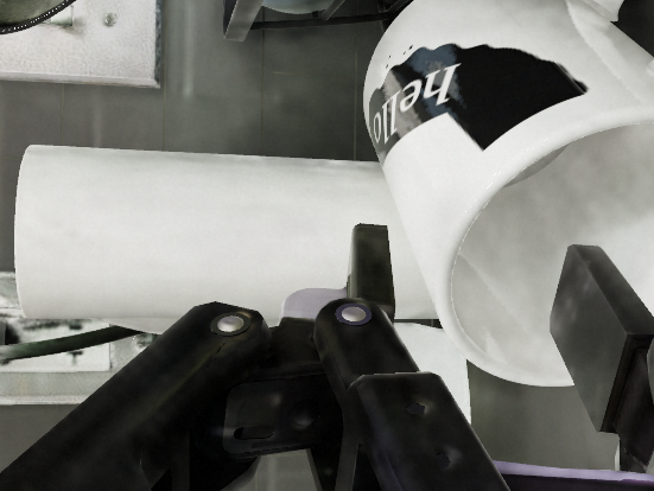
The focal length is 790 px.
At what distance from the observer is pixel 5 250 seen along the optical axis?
0.397 m

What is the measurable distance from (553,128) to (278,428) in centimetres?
9.5

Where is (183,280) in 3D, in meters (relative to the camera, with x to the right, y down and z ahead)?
(-0.052, 0.013, 0.284)

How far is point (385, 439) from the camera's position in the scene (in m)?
0.089

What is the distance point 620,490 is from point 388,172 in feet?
0.509

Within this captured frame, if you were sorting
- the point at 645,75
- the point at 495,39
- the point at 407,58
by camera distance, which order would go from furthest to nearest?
the point at 407,58, the point at 495,39, the point at 645,75

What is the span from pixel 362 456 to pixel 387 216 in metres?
0.202

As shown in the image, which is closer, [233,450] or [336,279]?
[233,450]

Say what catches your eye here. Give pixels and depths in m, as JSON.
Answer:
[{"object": "black cable", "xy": [48, 346], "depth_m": 0.337}, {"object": "black dish rack", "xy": [241, 6], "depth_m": 0.321}]

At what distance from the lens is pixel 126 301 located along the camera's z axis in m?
0.287

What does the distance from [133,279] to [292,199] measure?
0.064 meters

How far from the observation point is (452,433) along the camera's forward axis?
0.296 ft

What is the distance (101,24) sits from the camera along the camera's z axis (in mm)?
403

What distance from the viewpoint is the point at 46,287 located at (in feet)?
0.909

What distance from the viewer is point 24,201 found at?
27.1 centimetres

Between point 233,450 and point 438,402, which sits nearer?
point 438,402

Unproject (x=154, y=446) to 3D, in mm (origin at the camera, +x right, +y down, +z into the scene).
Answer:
(-20, 24, 93)

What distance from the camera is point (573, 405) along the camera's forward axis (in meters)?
0.297
